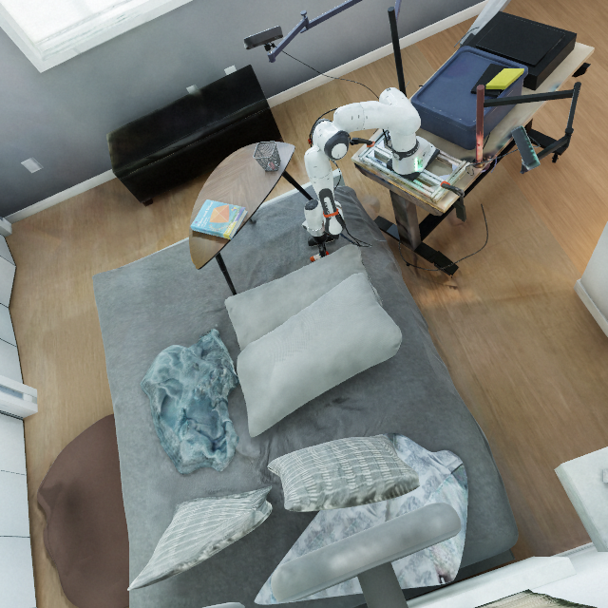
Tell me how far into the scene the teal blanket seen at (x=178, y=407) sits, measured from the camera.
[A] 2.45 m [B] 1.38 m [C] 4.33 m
A

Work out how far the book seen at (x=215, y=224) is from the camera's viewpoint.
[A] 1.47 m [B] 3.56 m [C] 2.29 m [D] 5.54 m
C

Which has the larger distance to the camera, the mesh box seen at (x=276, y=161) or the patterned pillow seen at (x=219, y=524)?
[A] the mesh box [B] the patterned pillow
A

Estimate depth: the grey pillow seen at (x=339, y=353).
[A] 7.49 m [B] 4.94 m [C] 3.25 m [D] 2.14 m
D

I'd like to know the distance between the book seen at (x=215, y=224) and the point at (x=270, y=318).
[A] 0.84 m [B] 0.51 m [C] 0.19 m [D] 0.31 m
B

